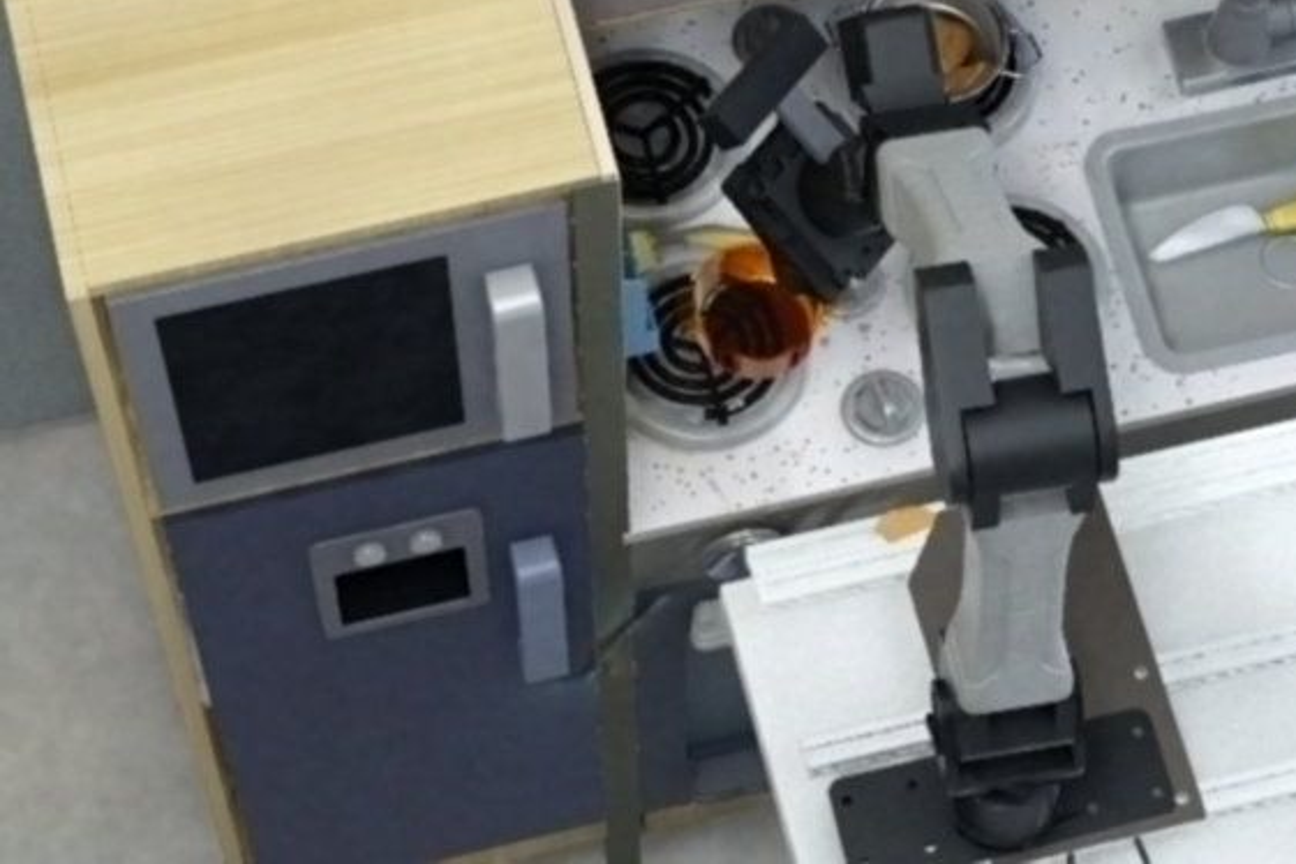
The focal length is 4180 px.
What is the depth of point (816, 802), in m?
2.502
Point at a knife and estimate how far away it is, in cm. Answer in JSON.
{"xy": [1195, 239], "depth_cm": 281.4}
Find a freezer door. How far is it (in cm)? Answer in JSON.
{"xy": [486, 308], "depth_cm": 233.0}
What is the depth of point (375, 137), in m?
2.252
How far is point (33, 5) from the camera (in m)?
2.289
